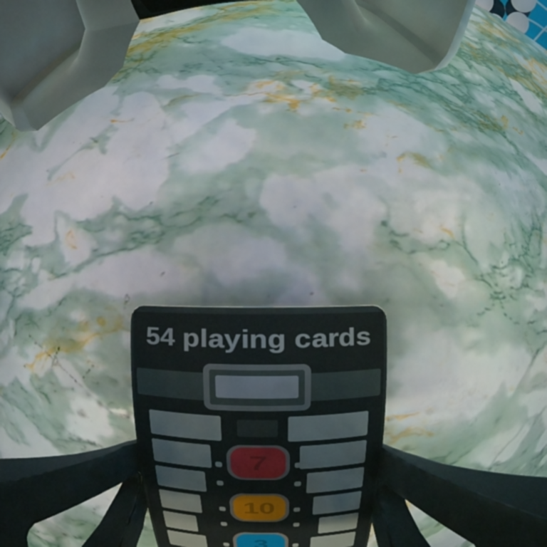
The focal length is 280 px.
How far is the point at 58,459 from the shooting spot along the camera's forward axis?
1.47 inches

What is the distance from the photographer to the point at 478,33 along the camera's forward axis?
0.541ft

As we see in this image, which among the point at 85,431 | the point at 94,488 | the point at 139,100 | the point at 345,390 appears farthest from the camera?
the point at 139,100

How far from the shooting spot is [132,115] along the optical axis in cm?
12.6

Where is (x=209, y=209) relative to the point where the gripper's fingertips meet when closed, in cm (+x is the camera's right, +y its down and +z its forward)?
(-2.4, -9.0, 4.5)

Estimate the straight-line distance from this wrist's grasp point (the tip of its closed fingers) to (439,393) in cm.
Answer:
9.2

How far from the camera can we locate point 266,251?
117 mm

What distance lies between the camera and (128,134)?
0.406ft

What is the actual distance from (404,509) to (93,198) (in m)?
0.18

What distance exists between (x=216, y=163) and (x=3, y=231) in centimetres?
14.2

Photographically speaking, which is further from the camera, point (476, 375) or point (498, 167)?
point (498, 167)

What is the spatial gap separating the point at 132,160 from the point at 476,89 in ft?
0.81

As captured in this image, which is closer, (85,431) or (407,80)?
(85,431)

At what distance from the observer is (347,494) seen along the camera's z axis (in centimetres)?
6.0

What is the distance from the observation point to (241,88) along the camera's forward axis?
0.13 metres

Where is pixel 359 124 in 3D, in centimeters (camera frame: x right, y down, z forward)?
(4.6, -7.9, 12.9)

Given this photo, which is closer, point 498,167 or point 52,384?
point 52,384

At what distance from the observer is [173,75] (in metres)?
0.13

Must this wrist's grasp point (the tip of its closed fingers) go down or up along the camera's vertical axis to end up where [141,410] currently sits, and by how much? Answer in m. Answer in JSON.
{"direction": "up", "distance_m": 0.025}

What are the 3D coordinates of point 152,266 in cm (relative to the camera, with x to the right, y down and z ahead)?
(-5.3, -0.3, 11.4)

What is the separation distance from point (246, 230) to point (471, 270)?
11.6 centimetres

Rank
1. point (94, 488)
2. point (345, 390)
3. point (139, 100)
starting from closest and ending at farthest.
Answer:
point (94, 488) < point (345, 390) < point (139, 100)

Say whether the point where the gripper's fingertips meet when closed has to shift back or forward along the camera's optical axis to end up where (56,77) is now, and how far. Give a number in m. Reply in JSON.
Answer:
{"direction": "back", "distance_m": 0.060}

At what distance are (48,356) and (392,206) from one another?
0.613ft

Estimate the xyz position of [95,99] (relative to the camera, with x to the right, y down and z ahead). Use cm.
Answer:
(-11.3, -11.1, 12.8)

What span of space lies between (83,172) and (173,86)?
0.232 ft

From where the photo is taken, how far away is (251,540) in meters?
0.06
